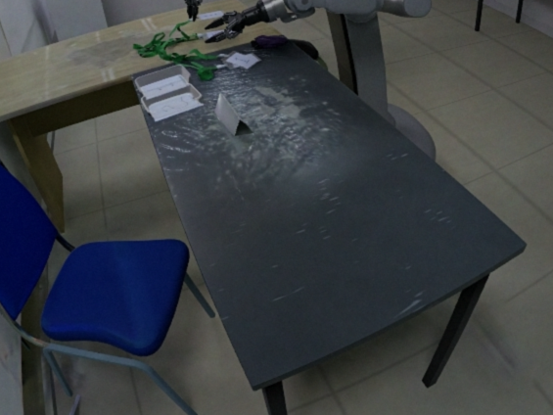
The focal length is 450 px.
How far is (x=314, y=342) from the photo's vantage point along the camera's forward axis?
0.732 metres

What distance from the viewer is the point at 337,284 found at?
2.667ft

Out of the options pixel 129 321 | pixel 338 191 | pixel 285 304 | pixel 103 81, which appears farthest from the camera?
pixel 103 81

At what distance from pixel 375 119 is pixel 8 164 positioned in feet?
4.677

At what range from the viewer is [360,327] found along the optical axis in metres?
0.744

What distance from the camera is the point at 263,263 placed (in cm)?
86.0

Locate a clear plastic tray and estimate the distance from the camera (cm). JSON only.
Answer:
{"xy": [190, 95], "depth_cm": 133.9}

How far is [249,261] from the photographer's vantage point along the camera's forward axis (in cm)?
86.6

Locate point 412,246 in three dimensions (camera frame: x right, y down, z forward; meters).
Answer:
(0.267, 0.080, 0.859)

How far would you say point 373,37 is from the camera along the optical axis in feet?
4.858

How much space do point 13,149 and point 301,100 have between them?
1.297 metres

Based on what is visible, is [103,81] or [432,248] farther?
[103,81]

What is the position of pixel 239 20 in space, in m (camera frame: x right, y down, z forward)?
(-0.103, -0.513, 1.155)

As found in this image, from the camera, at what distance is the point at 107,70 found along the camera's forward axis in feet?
5.026

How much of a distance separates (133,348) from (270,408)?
37.3cm

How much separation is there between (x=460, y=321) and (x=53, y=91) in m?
1.505

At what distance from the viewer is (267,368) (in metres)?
0.703

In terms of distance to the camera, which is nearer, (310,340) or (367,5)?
(310,340)
